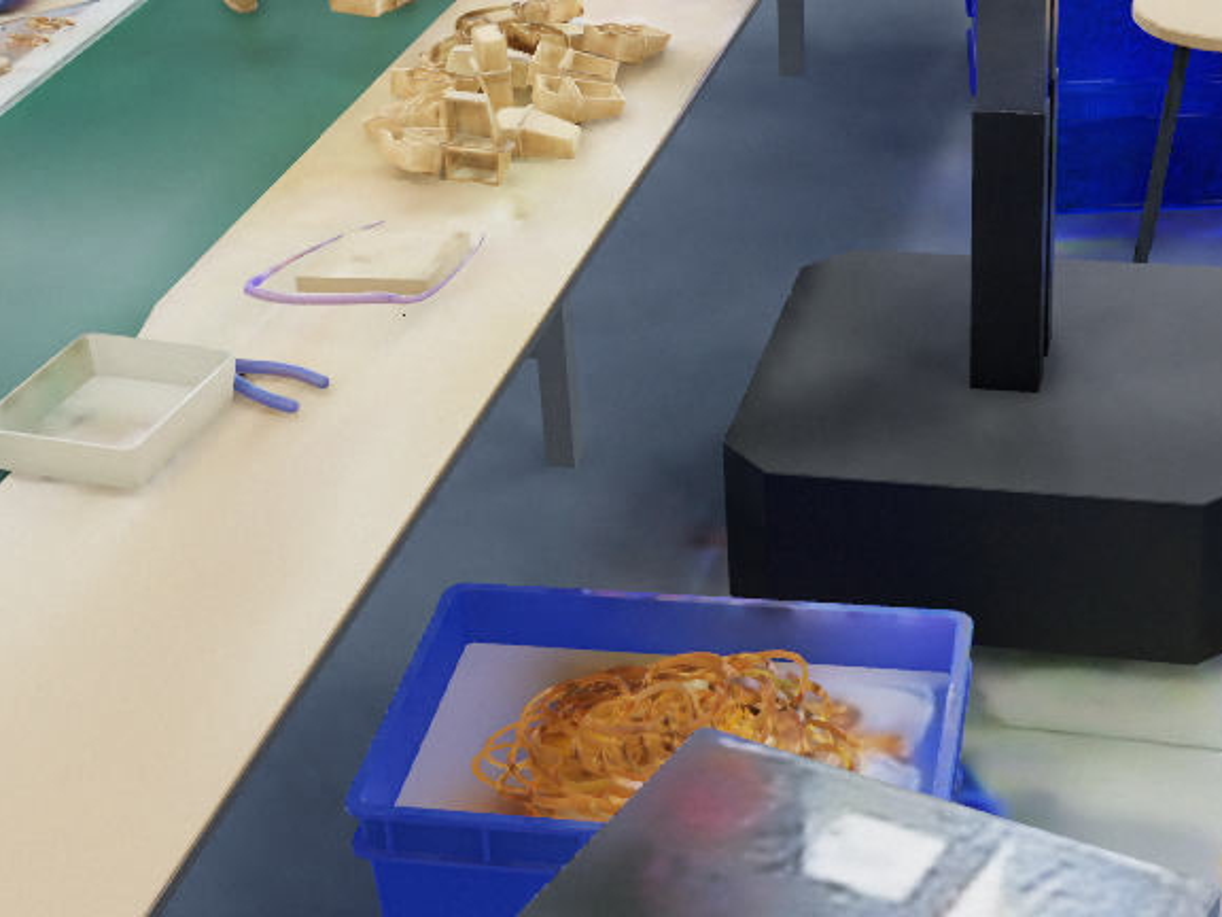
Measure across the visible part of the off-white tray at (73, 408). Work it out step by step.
Real size ≈ 16.1 cm
Edges: (4, 397), (207, 422)
Size in the image = sqrt((207 - 4)^2 + (422 - 397)^2) = 205 px
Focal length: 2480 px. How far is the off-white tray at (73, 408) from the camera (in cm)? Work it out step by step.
Depth = focal length * real size / size in the image = 2480 * 16.1 / 205 = 194.8 cm
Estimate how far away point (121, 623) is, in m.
1.722
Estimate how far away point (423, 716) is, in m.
2.570
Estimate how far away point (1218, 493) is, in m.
2.682
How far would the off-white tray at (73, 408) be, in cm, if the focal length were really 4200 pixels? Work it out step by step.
Depth = focal length * real size / size in the image = 4200 * 16.1 / 205 = 329.9 cm
